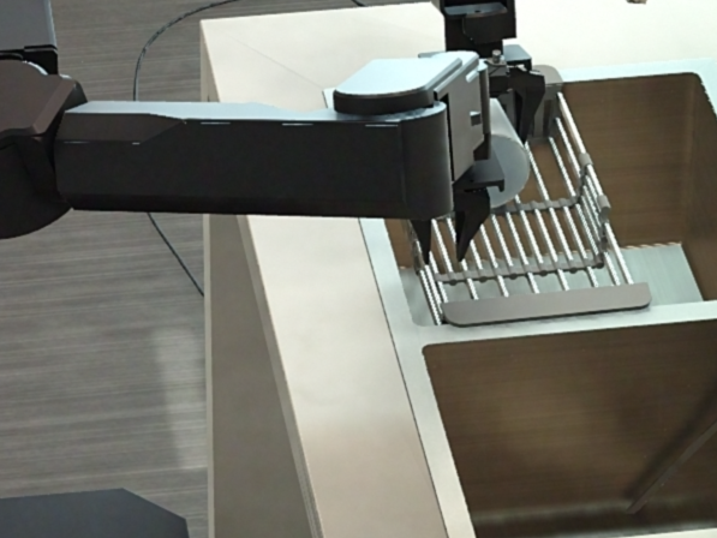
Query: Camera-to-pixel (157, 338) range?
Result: 469 cm
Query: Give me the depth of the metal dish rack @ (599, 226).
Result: 358 cm
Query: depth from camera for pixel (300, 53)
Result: 376 cm
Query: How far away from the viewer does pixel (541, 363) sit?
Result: 340 cm
